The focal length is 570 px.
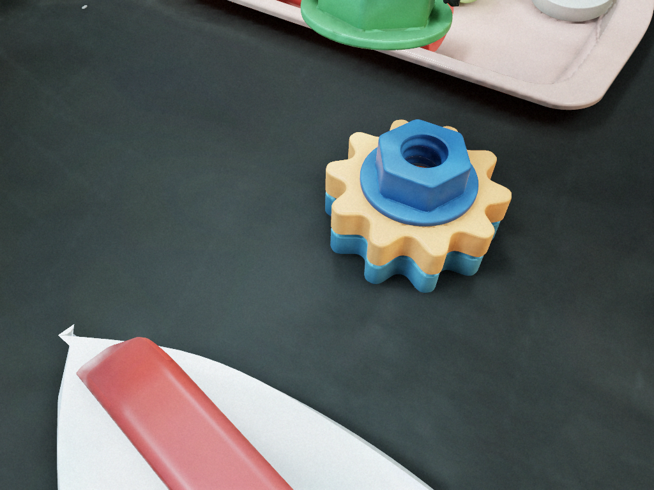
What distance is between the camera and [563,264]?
17.4cm

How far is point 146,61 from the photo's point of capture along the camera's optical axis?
0.232 metres

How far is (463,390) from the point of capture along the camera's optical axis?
0.149 meters

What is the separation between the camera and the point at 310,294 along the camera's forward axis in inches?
6.55

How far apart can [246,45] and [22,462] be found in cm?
17.5

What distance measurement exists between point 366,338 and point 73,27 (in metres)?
0.191

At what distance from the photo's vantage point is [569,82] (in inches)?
8.21

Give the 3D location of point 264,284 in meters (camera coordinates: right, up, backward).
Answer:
(-0.018, -0.012, -0.168)

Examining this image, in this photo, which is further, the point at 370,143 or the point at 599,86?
the point at 599,86

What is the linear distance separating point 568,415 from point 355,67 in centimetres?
15.3

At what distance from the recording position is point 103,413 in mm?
119

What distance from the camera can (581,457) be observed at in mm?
139

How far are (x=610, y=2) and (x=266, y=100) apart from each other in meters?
0.157

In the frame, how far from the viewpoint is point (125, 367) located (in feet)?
0.242

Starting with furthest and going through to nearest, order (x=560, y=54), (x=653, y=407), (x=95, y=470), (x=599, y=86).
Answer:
(x=560, y=54), (x=599, y=86), (x=653, y=407), (x=95, y=470)

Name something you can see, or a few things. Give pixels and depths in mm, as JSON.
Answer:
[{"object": "blue toy", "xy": [448, 152], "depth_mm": 157}, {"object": "yellow gear", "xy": [439, 242], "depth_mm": 153}]

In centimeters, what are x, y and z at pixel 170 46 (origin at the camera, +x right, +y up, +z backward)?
(-6.5, 8.3, -23.9)

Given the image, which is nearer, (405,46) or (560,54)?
(405,46)
